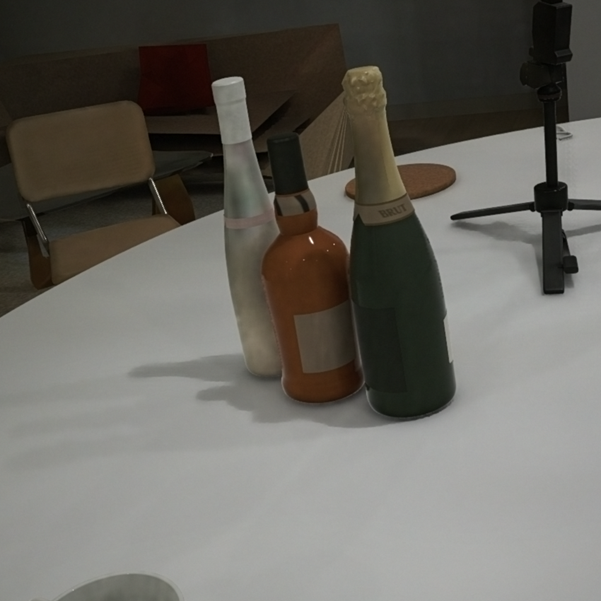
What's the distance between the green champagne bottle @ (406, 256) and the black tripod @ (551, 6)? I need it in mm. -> Approx. 456 millimetres.
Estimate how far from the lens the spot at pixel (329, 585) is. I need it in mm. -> Approx. 713 millimetres.
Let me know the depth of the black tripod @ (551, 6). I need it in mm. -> Approx. 1140 millimetres.
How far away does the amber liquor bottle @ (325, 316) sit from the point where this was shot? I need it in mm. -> Approx. 931 millimetres.
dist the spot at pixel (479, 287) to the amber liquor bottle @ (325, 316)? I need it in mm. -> Approx. 311 millimetres.
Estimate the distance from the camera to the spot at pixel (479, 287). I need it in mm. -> Approx. 1177 millimetres.
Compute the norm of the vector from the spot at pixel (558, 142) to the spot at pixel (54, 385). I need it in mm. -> Approx. 1013 millimetres.
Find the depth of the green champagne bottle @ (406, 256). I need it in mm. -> Approx. 859 millimetres.
